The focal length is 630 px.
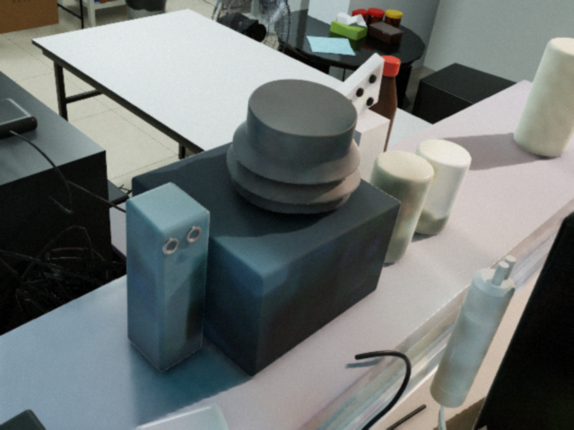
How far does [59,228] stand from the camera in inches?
38.87

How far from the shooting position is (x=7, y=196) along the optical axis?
889 mm

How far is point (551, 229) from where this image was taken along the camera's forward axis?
1399mm

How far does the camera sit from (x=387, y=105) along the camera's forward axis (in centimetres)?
106.8

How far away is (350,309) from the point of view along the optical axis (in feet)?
2.933

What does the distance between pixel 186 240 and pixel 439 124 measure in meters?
0.895

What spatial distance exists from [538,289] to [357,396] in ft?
1.063

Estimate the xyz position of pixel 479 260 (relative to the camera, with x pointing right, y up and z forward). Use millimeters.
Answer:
(315, -74, 1022)

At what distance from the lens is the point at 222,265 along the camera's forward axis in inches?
28.33

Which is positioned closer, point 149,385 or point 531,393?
point 149,385

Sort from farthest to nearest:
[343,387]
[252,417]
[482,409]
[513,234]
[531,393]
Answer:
[513,234] > [482,409] > [531,393] > [343,387] > [252,417]

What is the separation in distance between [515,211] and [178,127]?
111.9cm

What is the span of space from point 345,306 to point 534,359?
0.259m

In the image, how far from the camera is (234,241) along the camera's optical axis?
721 millimetres

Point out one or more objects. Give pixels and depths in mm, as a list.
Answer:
- blue upright block (169, 292): 695 mm
- dark grey stacked cylinders (284, 130): 723 mm

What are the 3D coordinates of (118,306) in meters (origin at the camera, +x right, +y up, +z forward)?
(-0.228, -0.124, 0.846)

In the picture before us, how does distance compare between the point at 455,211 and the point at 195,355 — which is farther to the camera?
the point at 455,211

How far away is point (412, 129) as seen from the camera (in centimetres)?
210.7
